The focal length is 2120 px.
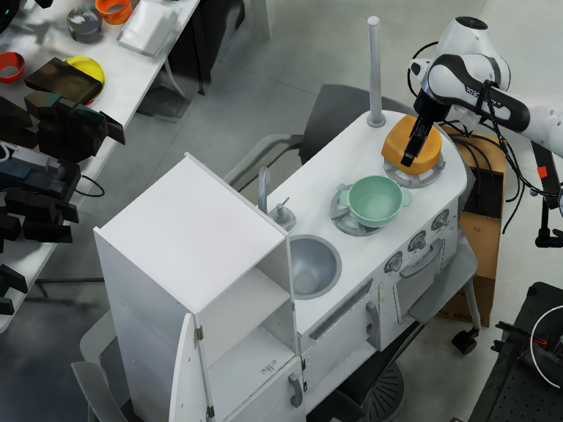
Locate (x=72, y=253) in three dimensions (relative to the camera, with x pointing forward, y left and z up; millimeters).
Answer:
(5617, 555, -112)

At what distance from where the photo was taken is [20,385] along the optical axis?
525.0 centimetres

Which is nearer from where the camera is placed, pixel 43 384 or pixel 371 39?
pixel 371 39

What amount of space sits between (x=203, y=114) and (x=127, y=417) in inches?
49.48

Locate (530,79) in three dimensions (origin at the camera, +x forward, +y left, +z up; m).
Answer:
(5.873, -0.690, 0.365)

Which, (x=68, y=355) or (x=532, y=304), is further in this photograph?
(x=68, y=355)

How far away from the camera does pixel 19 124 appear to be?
16.620 feet

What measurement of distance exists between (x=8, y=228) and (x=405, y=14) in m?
1.622

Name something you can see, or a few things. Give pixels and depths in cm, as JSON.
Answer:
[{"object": "cabinet door", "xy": [320, 357], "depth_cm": 460.9}, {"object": "tap spout", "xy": [262, 174], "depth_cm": 448.0}, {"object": "light green bowl", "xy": [385, 193], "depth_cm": 459.0}]

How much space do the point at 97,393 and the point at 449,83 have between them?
40.64 inches

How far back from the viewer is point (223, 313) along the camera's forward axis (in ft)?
14.111

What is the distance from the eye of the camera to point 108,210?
5687 mm

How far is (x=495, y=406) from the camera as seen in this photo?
4476 millimetres

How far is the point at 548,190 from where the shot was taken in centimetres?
434.5

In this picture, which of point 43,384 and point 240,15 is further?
point 240,15

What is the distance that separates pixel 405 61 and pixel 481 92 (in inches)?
70.41

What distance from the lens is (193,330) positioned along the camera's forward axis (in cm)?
408.1

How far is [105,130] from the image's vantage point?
4.973 metres
